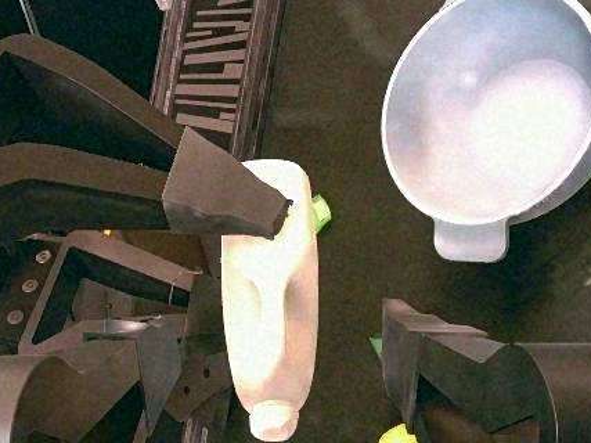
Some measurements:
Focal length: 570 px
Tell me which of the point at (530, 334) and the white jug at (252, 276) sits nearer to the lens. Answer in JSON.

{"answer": "white jug at (252, 276)"}

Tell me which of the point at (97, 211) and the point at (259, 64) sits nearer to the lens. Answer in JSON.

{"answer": "point at (97, 211)"}

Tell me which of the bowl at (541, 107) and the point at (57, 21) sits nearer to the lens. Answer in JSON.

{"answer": "bowl at (541, 107)"}

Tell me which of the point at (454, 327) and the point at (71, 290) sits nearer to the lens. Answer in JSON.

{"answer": "point at (454, 327)"}

